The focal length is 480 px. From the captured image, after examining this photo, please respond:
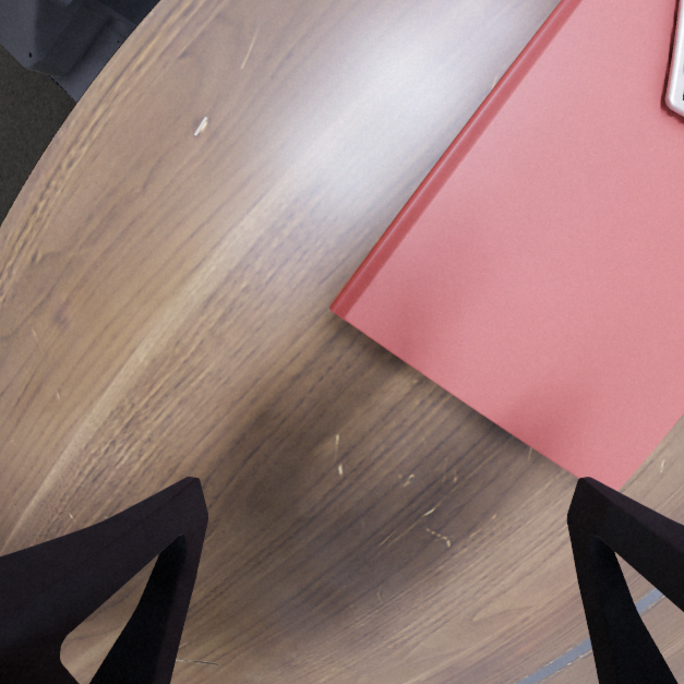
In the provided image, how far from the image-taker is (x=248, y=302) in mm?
219

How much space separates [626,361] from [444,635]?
8.60 inches

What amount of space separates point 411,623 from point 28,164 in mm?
1360

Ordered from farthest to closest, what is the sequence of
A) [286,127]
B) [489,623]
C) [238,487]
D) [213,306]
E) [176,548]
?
[489,623] > [238,487] > [213,306] > [286,127] > [176,548]

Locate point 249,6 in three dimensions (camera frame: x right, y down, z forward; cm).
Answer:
(-4.5, -14.9, 17.8)

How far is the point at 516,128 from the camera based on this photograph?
152 mm

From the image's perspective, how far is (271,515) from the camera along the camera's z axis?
0.254 m

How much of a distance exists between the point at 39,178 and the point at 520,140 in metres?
0.230

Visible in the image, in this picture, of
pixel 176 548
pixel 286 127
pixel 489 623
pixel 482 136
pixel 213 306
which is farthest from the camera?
pixel 489 623

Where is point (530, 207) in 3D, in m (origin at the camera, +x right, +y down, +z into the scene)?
(0.068, -0.048, 0.161)

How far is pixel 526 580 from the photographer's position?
259 millimetres

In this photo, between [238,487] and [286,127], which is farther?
[238,487]

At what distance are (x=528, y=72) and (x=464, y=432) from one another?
0.165 m

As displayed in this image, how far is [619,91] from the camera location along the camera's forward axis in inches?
5.64

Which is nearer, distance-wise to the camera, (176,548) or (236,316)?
(176,548)

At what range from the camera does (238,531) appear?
0.260 metres

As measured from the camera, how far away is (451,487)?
24.0 centimetres

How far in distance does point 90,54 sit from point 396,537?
3.209 feet

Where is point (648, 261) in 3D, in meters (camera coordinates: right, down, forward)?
(0.120, -0.029, 0.162)

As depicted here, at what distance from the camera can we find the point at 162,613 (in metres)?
0.090

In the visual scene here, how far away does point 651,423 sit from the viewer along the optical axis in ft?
0.600

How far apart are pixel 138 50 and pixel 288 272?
0.131m

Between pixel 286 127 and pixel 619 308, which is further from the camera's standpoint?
pixel 286 127
